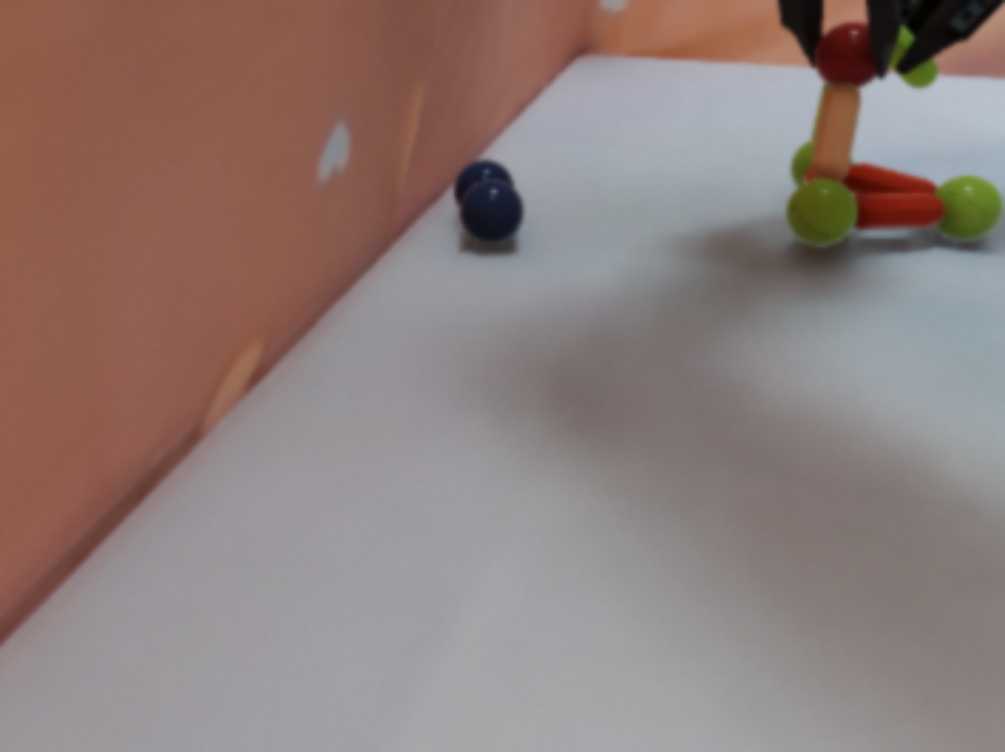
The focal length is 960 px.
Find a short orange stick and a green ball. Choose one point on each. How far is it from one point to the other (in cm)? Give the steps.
Short orange stick: pixel (824, 160), depth ≈ 49.5 cm
Green ball: pixel (969, 211), depth ≈ 49.9 cm
Offset across the image ≈ 8.1 cm
Depth offset = 49.9 - 49.5 = 0.4 cm
Straight-line distance = sqrt(offset across the image^2 + depth offset^2) = sqrt(8.1^2 + 0.4^2) = 8.1 cm
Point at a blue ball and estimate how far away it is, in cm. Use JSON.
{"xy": [489, 219], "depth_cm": 50.1}
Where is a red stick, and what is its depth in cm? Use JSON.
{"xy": [901, 205], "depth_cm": 49.9}
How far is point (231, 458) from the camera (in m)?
0.344
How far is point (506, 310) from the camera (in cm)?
44.9
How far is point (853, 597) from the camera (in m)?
0.279
